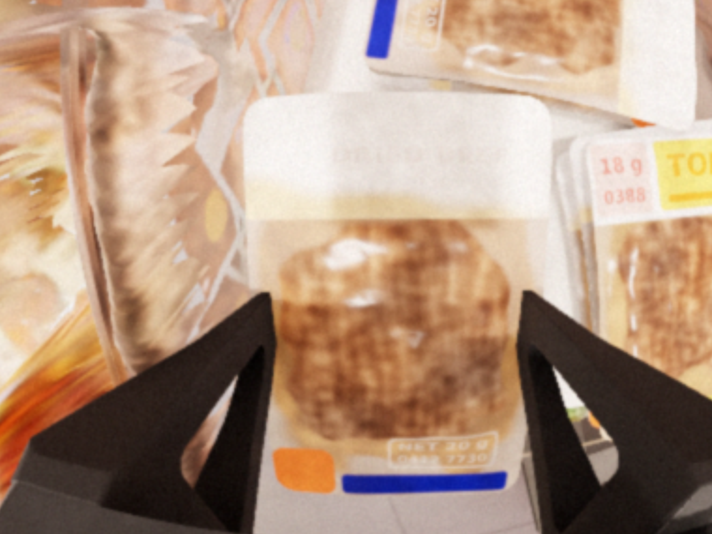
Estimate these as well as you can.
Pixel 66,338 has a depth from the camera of 3 inches.
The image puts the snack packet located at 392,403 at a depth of 5 inches.
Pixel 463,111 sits 4 inches from the camera.
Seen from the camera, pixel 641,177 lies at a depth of 5 inches.
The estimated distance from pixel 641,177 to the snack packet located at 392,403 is 5 inches.
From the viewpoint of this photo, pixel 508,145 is 4 inches away.
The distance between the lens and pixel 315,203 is 4 inches.
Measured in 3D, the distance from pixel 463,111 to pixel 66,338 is 4 inches.
